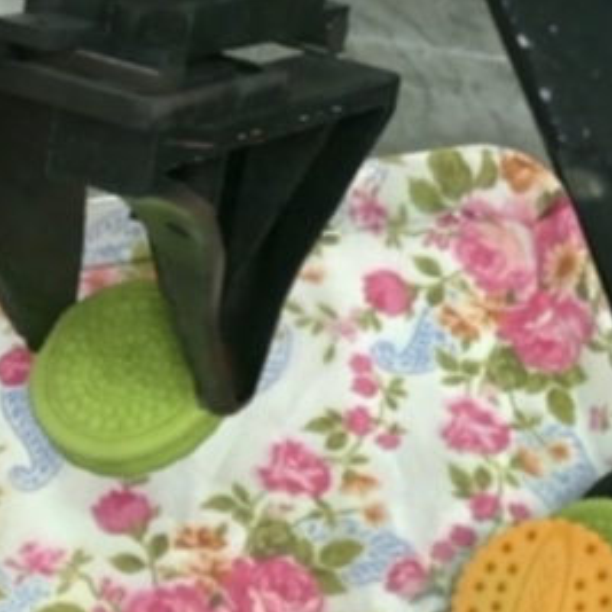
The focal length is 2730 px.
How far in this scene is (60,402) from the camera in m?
0.583

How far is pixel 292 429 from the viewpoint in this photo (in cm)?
76.1

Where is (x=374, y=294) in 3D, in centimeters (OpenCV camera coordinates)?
(2.0, -0.3, 78.9)

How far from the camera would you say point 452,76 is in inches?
33.15

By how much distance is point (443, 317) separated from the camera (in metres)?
0.788

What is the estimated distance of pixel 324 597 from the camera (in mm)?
733

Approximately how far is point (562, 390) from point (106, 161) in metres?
0.329

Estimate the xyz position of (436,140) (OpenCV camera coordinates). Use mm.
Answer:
(39, -50, 828)

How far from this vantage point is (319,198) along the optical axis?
564 millimetres

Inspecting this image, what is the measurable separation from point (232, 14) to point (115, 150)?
0.150 ft

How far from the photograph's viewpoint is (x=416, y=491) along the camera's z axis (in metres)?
0.755

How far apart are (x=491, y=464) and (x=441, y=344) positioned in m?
0.041

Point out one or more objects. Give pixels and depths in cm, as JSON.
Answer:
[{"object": "green cookie", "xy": [115, 411], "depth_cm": 57.7}]

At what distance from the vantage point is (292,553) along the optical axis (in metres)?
0.739
